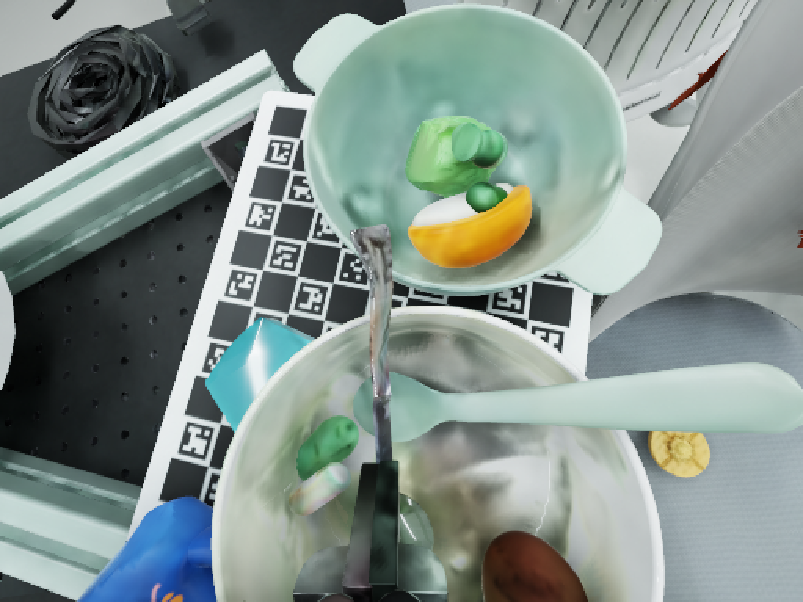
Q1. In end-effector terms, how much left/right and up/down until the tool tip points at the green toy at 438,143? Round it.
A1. Along its own axes, the gripper should go toward the green toy at 438,143 by 1 in right and 5 in up.

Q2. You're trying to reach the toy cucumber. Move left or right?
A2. The toy cucumber lies to the gripper's left.

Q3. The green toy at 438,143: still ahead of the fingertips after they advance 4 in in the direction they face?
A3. No

